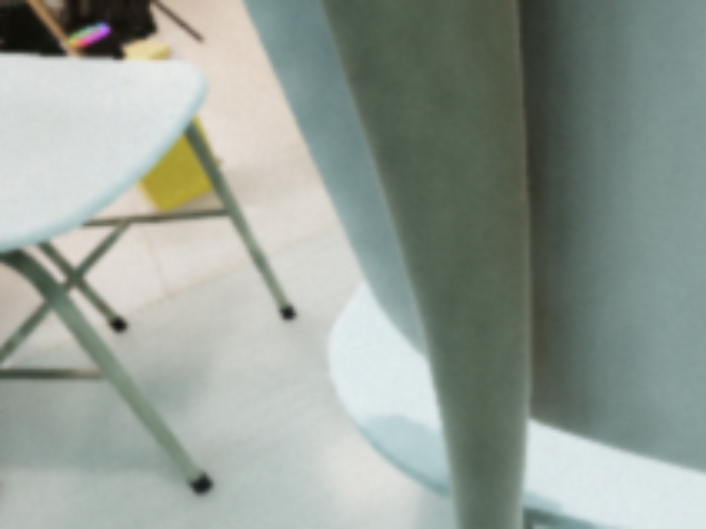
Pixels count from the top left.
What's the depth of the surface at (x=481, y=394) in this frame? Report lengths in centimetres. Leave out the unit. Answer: 10.5
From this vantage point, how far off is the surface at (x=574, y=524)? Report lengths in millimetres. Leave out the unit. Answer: 174
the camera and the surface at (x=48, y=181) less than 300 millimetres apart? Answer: Nope
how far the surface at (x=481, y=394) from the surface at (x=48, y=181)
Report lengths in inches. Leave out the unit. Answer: 29.0
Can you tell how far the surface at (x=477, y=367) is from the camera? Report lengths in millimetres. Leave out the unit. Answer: 100
